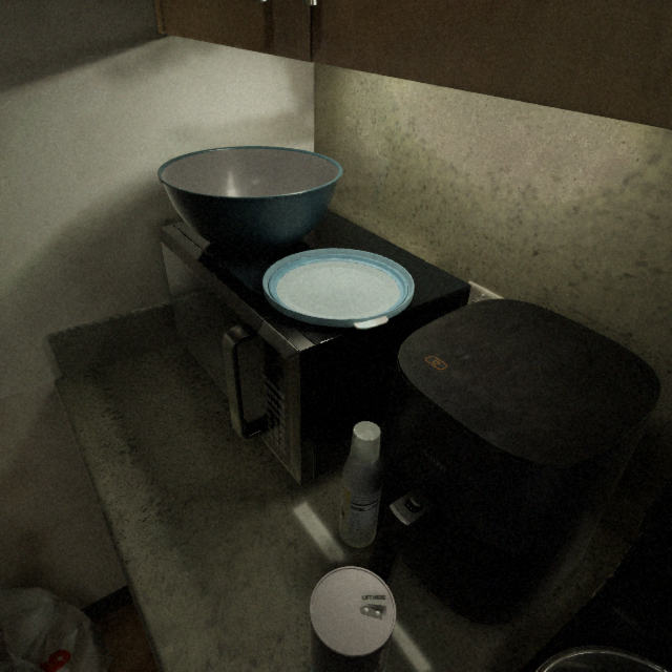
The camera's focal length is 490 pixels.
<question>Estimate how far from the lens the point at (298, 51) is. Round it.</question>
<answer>0.50 m</answer>
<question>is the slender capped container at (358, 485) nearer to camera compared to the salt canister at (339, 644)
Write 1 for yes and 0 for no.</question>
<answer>0</answer>
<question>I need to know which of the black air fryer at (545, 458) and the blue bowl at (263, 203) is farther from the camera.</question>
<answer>the blue bowl</answer>
